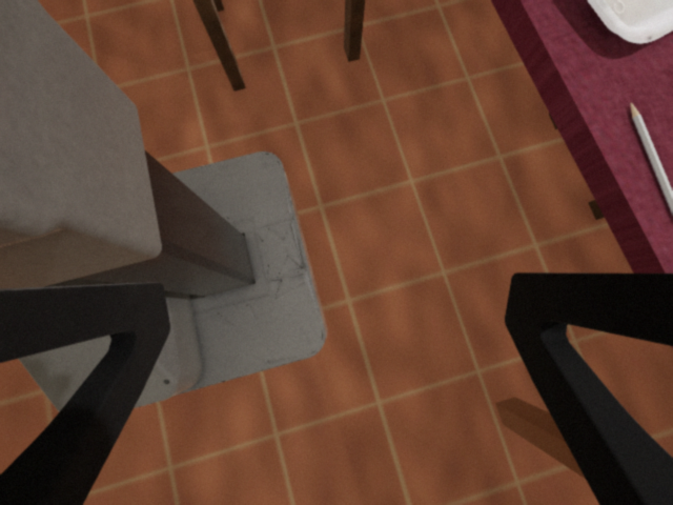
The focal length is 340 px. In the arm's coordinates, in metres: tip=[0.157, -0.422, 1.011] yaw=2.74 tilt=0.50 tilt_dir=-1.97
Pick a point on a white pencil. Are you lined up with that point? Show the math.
White pencil: pixel (645, 141)
Going straight down, the gripper lands at: (335, 313)
Offset right in the image ≈ 0.281 m
Offset up in the image ≈ 0.153 m
Image right, in the arm's axes = (cos(yaw), sin(yaw)) = (cos(2.74), sin(2.74)) = (-0.920, 0.391)
Image up, in the arm's axes = (-sin(yaw), cos(yaw)) = (-0.391, -0.920)
Move = offset right × image right + offset up × image up = 0.281 × (-0.920, 0.391) + 0.153 × (-0.391, -0.920) = (-0.318, -0.031) m
New position = tip + move = (0.157, -0.422) + (-0.318, -0.031) = (-0.161, -0.453) m
Distance to move = √((-0.318)² + (-0.031)²) = 0.320 m
Lined up (within 0.02 m)? 0.320 ≥ 0.02, so no
